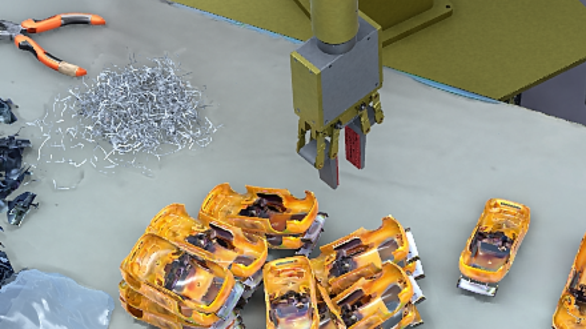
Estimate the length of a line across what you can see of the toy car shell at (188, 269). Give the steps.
True size ≈ 5.2 cm
Opposite edges: (174, 298), (196, 253)
Size in pixels = √((196 − 174)² + (298 − 253)²) = 50 px
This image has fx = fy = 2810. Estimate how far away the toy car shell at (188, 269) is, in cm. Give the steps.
Depth = focal length × true size / size in pixels = 2810 × 5.2 / 50 = 292.2 cm
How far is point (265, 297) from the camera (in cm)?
294.5
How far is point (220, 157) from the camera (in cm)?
316.3
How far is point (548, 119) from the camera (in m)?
3.23
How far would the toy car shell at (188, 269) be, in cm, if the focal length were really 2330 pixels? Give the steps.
Depth = focal length × true size / size in pixels = 2330 × 5.2 / 50 = 242.3 cm
